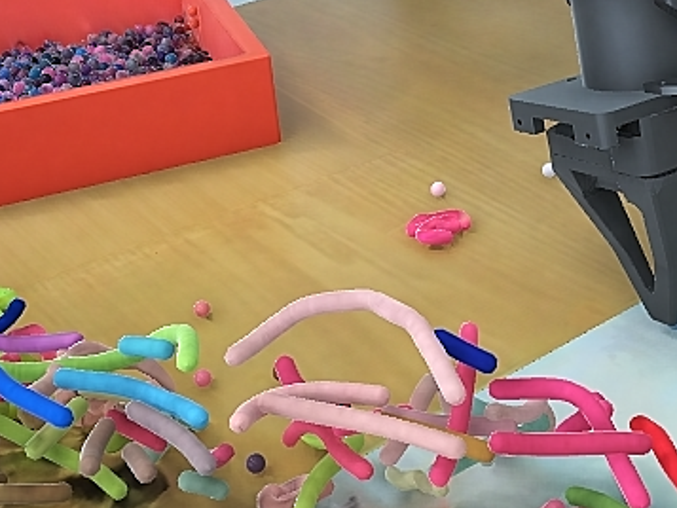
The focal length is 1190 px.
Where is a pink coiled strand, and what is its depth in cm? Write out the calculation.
Location: (420, 224)
Opposite edges: (405, 227), (468, 227)
Apparent span = 468 - 405 = 63 px
Physical span: about 3.0 cm
Distance from the camera = focal length * physical span / apparent span = 1190 * 3.0 / 63 = 56.7 cm
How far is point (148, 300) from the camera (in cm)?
54.6
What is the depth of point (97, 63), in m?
0.727
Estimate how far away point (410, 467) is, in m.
0.428
